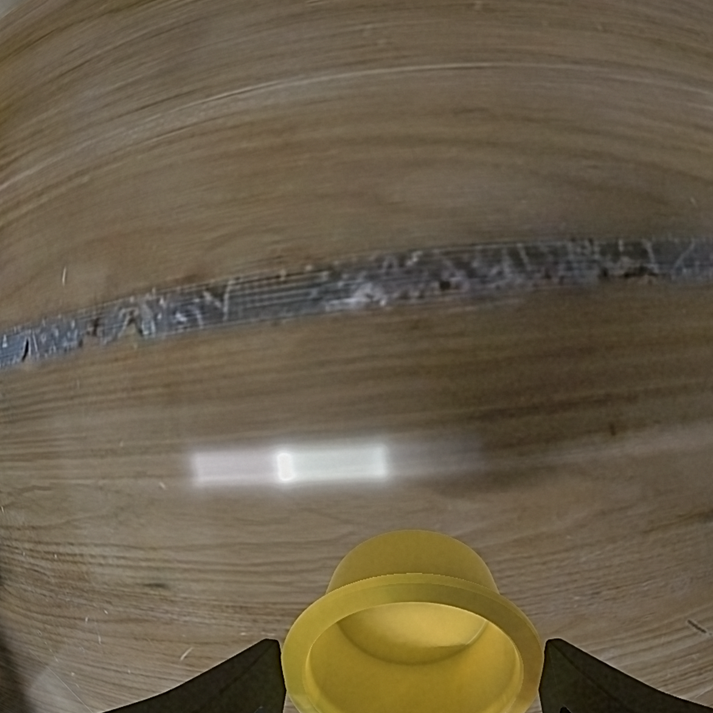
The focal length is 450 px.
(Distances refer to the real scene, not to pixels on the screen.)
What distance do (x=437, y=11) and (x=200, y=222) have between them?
14.6 centimetres

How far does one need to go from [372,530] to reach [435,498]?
0.03m

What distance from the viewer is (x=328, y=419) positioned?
18.2 centimetres

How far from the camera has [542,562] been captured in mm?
172

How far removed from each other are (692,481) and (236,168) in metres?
0.25

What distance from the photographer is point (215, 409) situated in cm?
18.9

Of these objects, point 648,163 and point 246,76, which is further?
point 246,76

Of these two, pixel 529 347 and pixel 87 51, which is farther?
pixel 87 51

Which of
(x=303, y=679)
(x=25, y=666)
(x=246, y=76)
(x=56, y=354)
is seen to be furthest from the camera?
(x=25, y=666)

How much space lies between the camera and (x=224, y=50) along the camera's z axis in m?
0.18

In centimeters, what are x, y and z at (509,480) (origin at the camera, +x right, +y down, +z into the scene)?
(6.3, 5.1, 17.3)

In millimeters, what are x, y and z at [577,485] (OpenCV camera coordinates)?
(93, 55, 169)

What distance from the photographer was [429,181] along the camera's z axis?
171mm

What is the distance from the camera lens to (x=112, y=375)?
197mm

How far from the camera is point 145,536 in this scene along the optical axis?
7.88 inches

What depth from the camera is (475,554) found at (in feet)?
0.32

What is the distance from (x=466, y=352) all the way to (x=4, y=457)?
0.27 metres
